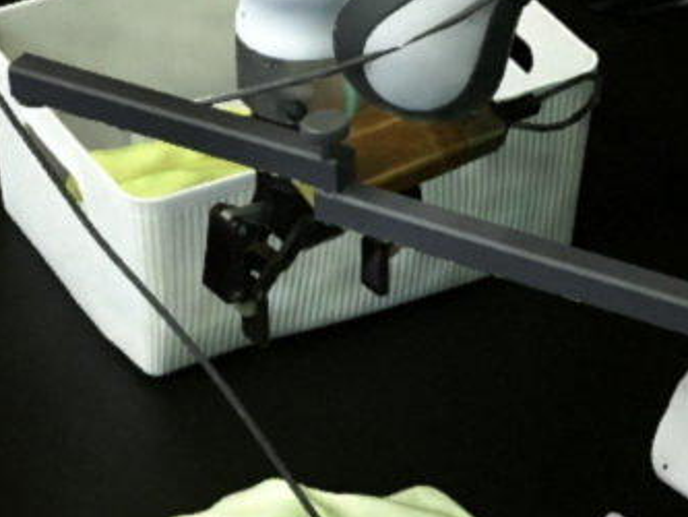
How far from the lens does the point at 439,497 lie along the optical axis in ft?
8.150

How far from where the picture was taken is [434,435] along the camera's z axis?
2.572 meters

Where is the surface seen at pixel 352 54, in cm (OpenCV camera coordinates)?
(0.5, -11.6, 208.6)

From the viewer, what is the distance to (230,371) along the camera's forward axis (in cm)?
263.6

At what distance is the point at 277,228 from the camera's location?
7.459 ft

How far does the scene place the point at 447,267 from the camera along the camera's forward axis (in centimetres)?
269.3

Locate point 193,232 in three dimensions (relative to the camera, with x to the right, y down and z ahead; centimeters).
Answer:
(-10.5, -1.8, 255.0)

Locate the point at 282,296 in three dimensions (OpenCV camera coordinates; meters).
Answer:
(-0.045, 0.028, 2.633)

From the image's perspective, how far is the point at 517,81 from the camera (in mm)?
2777

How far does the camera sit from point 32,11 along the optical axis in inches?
107.95

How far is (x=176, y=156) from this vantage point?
107.25 inches

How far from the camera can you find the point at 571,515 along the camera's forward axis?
8.191 ft
